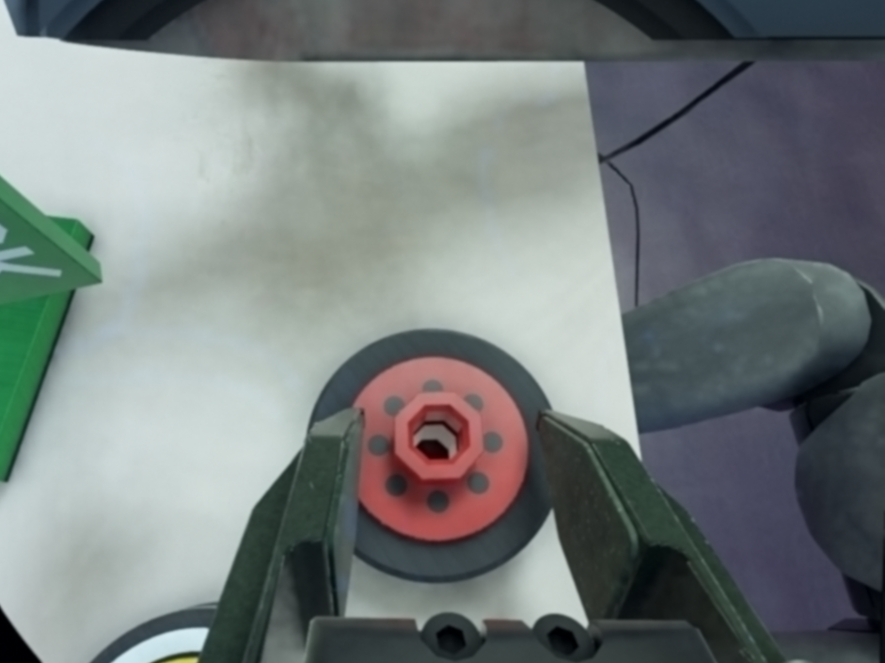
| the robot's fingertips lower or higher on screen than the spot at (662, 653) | Higher. |
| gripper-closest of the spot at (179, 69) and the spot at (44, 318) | The spot at (44, 318). |
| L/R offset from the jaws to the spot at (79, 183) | 13.5cm to the left. |
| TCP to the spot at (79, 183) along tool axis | 9.7cm. |
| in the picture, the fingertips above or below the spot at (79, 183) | Below. |
